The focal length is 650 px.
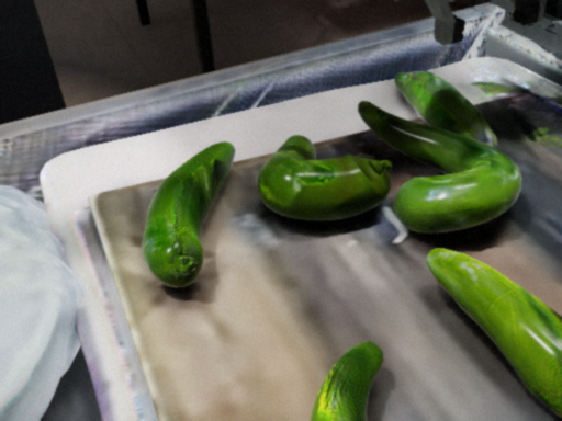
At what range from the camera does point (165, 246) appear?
371 mm

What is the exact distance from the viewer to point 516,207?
1.484 feet

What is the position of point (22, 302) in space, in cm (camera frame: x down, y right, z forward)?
(5.0, -14.2, 35.4)

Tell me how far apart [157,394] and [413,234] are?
19.8 cm

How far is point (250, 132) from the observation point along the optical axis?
567mm

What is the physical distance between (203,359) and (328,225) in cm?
13.7

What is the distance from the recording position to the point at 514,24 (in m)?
0.696

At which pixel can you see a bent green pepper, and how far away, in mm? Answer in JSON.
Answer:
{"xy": [345, 196], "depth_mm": 417}

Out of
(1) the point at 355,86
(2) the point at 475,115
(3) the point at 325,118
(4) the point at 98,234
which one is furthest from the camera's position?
(1) the point at 355,86

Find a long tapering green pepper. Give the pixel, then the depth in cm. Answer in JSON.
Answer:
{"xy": [495, 313], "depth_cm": 32.6}

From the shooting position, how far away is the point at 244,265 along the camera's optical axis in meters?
0.407

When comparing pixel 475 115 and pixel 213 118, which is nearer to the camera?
pixel 475 115

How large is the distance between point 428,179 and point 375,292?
0.082m

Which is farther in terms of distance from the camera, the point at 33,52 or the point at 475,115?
the point at 33,52

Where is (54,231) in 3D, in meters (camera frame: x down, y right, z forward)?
(0.015, -0.160, 0.456)

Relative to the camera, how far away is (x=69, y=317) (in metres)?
0.378

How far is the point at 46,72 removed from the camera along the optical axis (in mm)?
653

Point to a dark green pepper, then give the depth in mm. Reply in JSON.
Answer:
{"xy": [171, 262], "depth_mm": 367}

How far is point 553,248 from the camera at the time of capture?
417 millimetres

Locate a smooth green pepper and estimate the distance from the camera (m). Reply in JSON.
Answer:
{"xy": [353, 372], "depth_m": 0.304}

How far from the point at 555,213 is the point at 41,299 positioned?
0.339 m
